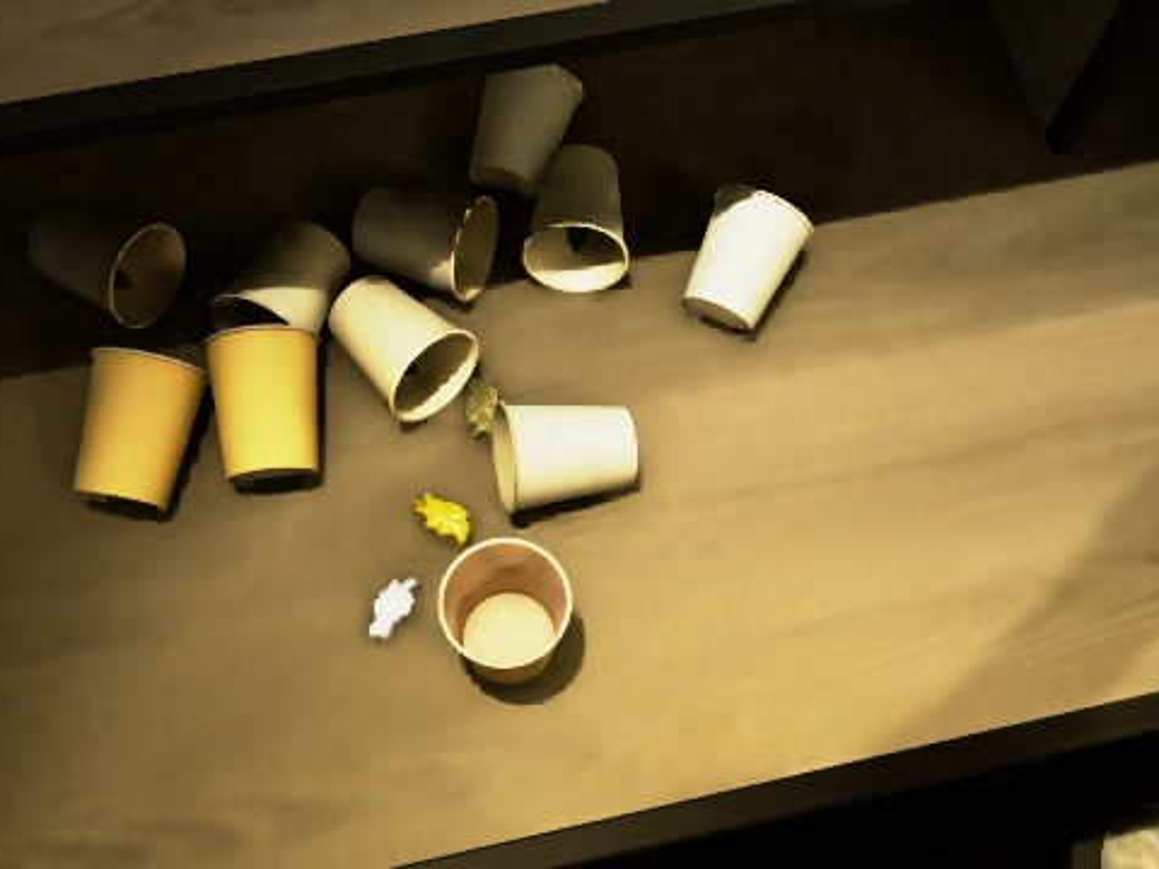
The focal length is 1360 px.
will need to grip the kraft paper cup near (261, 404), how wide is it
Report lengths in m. 0.065 m
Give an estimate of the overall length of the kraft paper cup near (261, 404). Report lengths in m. 0.104 m
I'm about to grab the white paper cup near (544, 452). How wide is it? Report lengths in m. 0.062 m
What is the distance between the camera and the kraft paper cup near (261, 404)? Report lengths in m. 0.881 m
